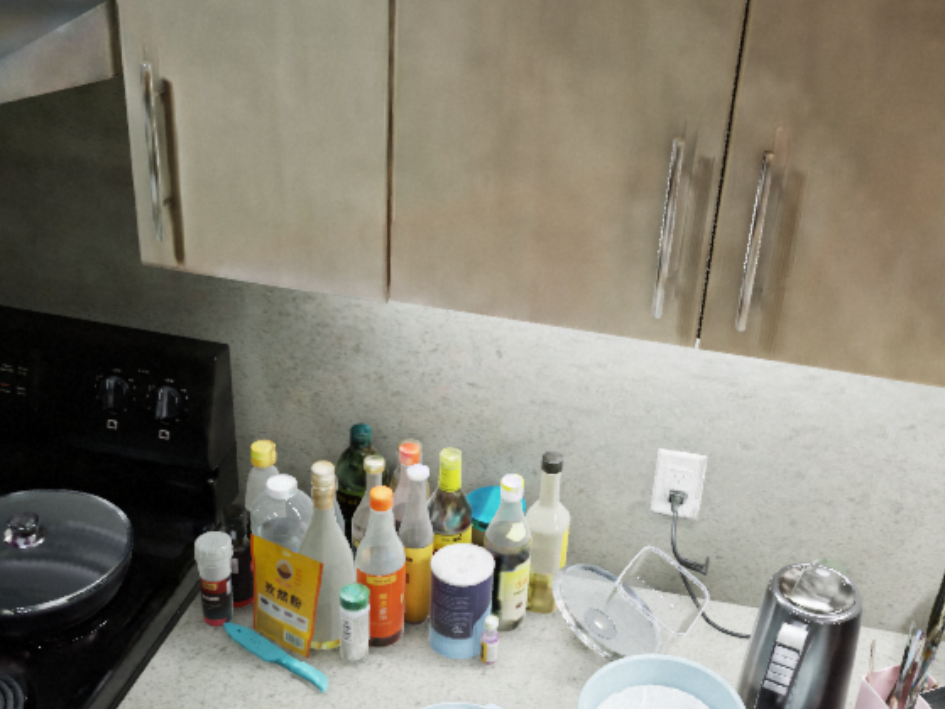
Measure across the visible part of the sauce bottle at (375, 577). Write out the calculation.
True size ≈ 6.9 cm
Opposite edges: (355, 577), (405, 577)
Size in pixels = 405 − 355 = 50 px
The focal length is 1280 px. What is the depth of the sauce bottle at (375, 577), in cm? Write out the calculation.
Distance = focal length × true size ÷ size in pixels = 1280 × 6.9 ÷ 50 = 176.6 cm
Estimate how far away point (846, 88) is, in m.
1.301
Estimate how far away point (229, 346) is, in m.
1.855
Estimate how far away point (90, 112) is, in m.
1.744
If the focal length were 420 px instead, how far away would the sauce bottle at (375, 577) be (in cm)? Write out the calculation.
Distance = focal length × true size ÷ size in pixels = 420 × 6.9 ÷ 50 = 58.0 cm
